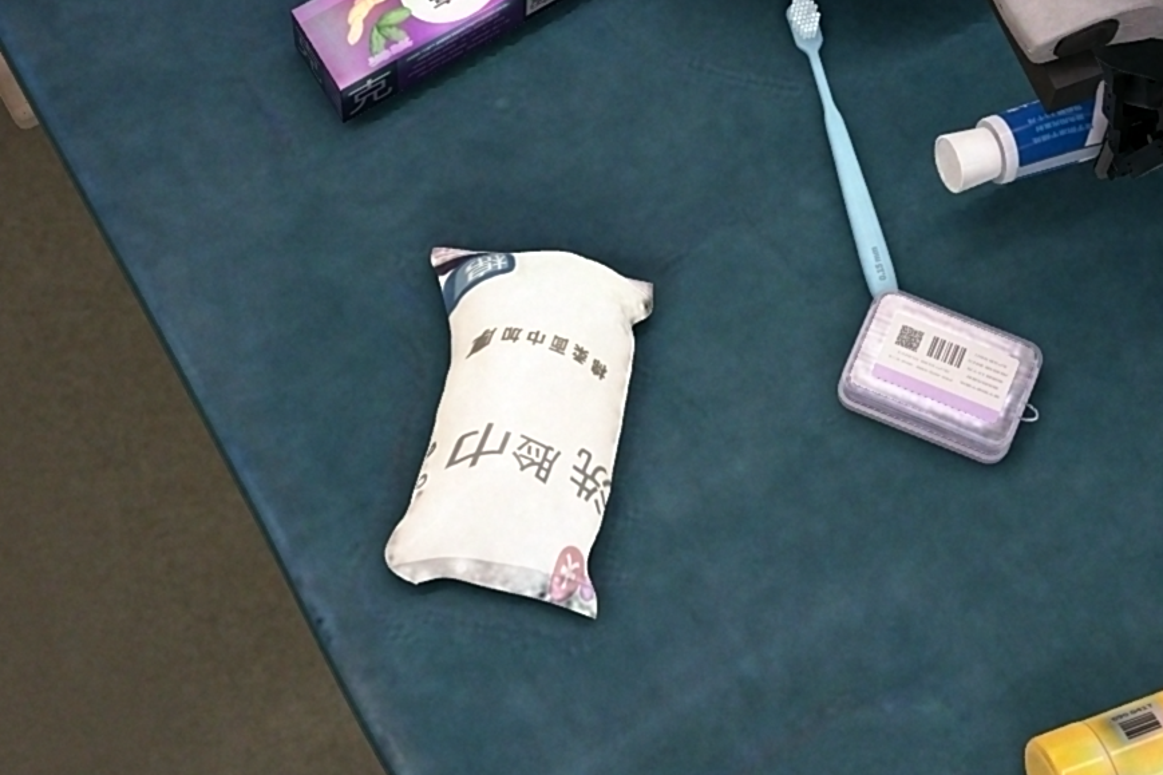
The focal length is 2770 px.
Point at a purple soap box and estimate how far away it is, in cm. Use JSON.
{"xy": [905, 337], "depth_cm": 144.1}
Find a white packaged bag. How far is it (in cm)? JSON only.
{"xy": [568, 354], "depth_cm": 140.9}
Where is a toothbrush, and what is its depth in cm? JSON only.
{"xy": [881, 271], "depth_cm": 147.5}
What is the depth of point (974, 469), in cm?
144.2
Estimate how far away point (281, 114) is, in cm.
150.1
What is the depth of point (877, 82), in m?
1.528
